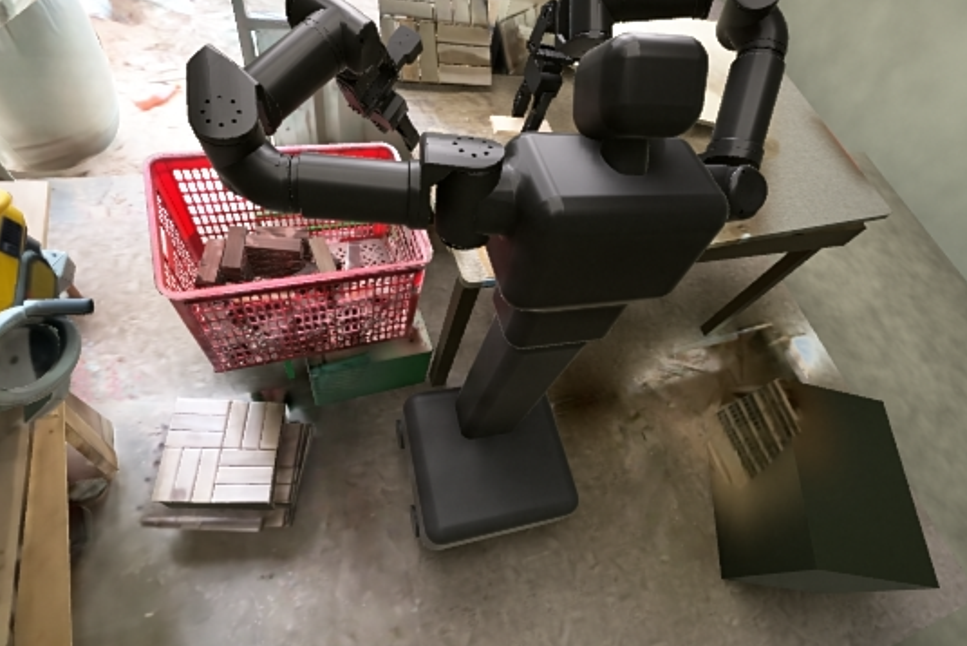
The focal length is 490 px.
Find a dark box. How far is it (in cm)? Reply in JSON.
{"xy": [799, 513], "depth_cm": 145.8}
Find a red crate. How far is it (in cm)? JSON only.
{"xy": [159, 178], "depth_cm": 121.6}
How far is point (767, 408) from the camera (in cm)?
167.8
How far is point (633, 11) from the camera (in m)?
0.836
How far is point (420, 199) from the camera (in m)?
0.641
